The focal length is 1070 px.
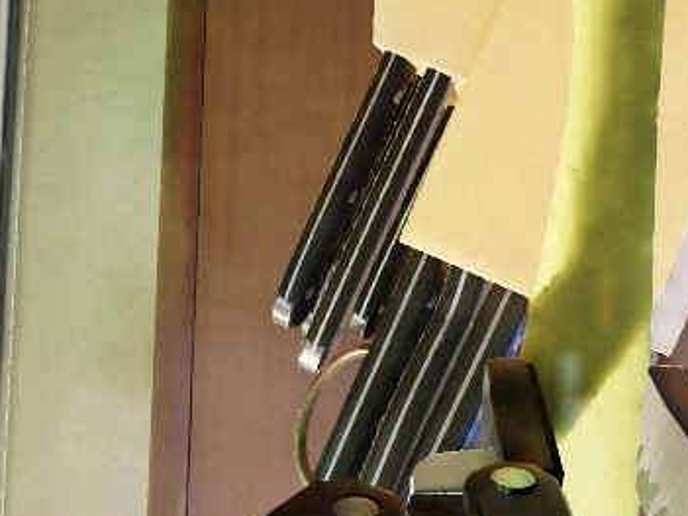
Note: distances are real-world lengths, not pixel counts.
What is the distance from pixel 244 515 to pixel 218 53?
0.762 feet

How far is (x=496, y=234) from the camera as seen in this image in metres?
0.352

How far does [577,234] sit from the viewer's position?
15.5 centimetres

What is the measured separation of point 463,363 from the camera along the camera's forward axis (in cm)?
35.4

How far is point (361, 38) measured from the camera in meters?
0.526

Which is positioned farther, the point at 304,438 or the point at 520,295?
the point at 304,438

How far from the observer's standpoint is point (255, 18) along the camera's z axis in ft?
1.806

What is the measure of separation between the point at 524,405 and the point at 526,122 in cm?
21.8

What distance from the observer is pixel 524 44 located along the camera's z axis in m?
0.357

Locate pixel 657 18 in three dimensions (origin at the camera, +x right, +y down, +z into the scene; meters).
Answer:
(0.043, -0.033, 0.147)

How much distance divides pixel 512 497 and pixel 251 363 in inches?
16.31

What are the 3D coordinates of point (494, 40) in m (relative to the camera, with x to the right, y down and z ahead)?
(0.051, -0.073, 0.361)

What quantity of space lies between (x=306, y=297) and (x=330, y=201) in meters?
0.036

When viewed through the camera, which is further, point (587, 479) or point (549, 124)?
point (549, 124)

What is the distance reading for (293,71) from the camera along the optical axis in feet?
1.767

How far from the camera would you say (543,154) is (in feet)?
1.147

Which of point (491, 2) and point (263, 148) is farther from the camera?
point (263, 148)
